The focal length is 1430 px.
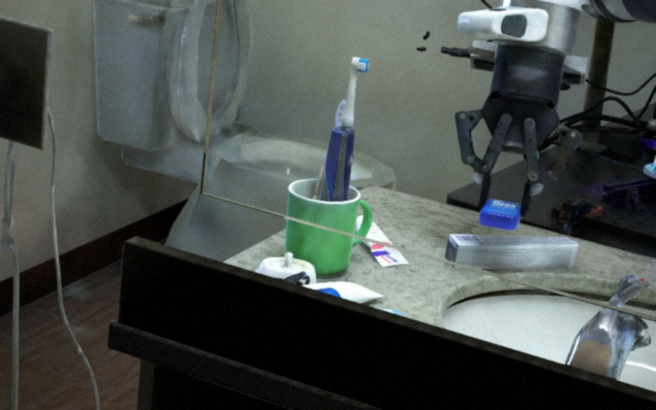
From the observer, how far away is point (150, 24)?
329.0 cm

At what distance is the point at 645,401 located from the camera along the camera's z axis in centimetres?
111.2

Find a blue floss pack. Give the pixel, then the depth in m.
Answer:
(499, 211), 1.534 m

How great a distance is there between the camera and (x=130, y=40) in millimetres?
3330

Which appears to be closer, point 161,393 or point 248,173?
point 161,393

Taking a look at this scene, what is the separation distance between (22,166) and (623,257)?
1934 millimetres

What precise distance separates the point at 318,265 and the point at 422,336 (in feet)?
1.029

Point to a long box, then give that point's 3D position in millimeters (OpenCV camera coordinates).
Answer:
[494, 250], at (182, 50, 1568)

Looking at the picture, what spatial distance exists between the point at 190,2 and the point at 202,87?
0.785ft

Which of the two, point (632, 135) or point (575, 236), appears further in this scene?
point (632, 135)

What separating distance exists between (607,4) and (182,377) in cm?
62.3

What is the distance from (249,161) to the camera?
3386 mm

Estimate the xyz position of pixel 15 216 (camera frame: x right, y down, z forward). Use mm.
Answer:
(-722, 27, 3306)

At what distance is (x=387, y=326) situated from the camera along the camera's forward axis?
47.22 inches

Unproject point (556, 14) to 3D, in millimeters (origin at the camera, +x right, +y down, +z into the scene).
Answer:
(241, -201, 1509)

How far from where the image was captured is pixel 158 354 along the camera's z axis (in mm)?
1314

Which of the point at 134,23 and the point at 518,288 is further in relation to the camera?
the point at 134,23

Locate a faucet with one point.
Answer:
(599, 337)

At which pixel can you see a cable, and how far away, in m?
(55,160), 1.394 m

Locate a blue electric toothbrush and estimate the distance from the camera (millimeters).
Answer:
(338, 140), 1460 millimeters

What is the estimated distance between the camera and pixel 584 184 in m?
2.086

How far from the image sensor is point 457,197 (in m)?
1.957
